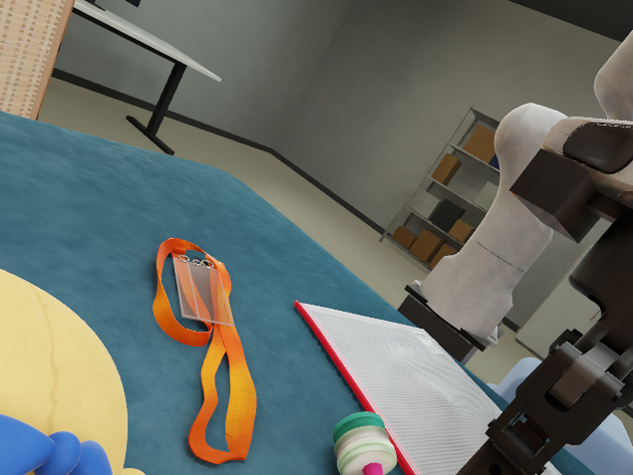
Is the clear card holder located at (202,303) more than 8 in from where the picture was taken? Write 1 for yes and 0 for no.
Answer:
1
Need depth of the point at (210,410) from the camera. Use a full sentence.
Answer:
The photo places the point at (210,410) at a depth of 10.1 in.
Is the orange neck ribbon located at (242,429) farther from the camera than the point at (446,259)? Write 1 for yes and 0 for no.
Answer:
0
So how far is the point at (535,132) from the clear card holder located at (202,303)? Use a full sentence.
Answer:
The straight-line distance between the point at (535,132) and the clear card holder located at (202,303) is 23.1 in.
